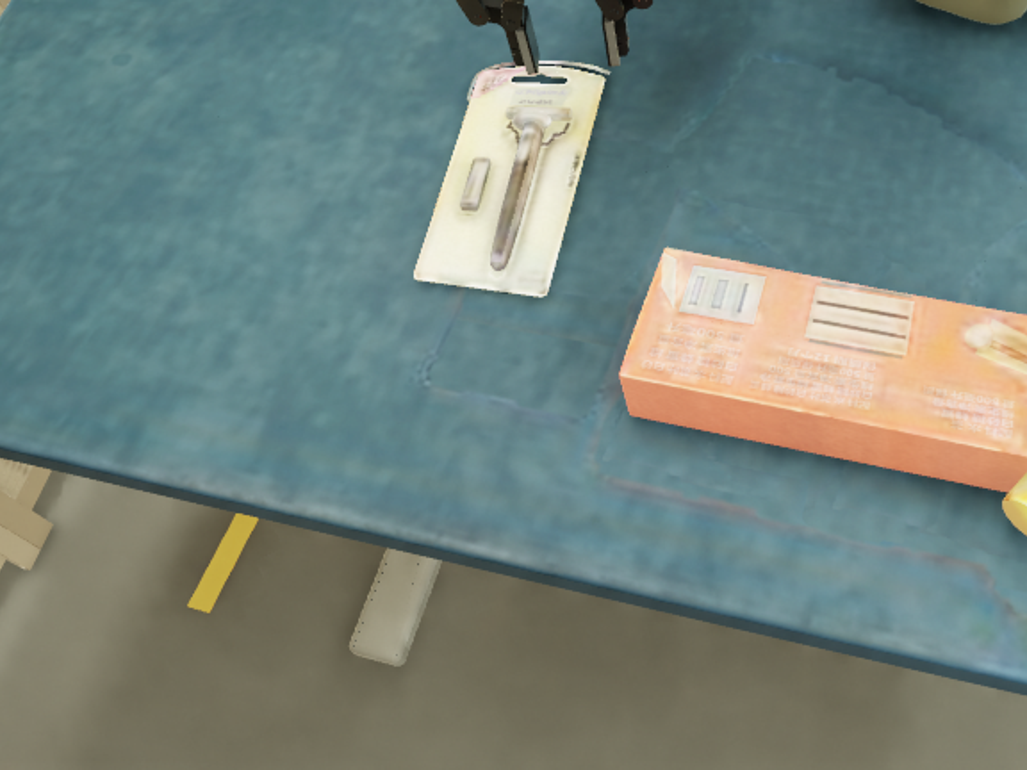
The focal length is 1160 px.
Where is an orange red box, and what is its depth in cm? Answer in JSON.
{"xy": [826, 369], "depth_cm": 63.5}
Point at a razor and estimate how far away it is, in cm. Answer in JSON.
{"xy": [530, 205], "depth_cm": 77.6}
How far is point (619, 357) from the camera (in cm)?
71.5
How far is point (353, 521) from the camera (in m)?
0.687
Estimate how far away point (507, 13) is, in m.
0.681
